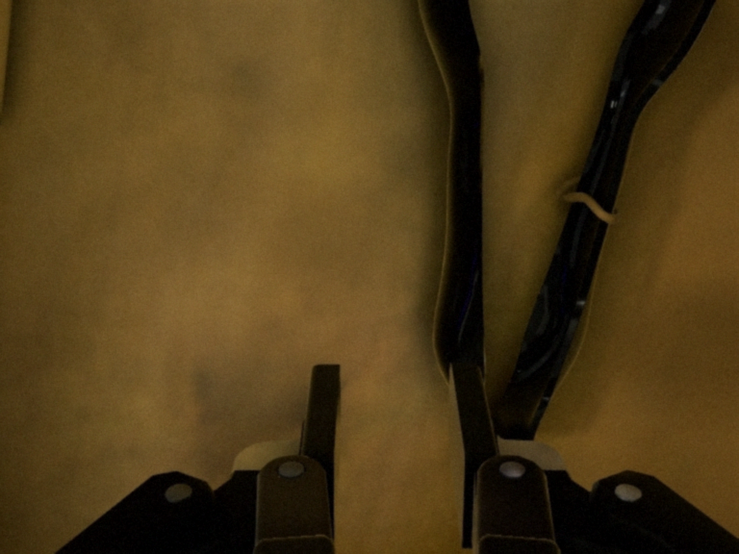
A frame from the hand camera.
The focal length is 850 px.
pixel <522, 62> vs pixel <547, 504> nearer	pixel <547, 504>
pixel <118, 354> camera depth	236 mm
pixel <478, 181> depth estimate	214 mm
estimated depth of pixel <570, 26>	226 mm
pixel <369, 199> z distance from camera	234 mm
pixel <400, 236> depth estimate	241 mm
